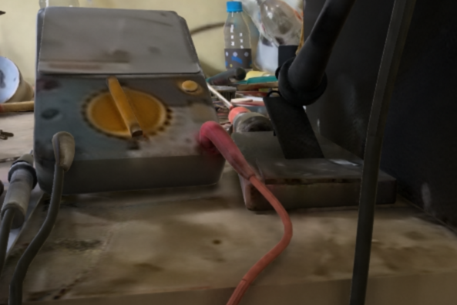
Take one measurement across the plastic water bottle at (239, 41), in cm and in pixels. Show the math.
Real span ≈ 4.9 cm
Edges: (224, 43), (250, 41)
Span in pixels = sqrt((250 - 224)^2 + (43 - 41)^2) = 26 px
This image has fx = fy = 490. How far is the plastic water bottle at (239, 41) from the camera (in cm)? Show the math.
Distance from the camera = focal length * real span / span in pixels = 490 * 4.9 / 26 = 92.3 cm
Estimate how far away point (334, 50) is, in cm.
34.6
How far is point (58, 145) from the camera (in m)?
0.22
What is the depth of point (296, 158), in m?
0.29
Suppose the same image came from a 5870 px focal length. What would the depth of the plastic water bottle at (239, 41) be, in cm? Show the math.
Distance from the camera = focal length * real span / span in pixels = 5870 * 4.9 / 26 = 1106.3 cm
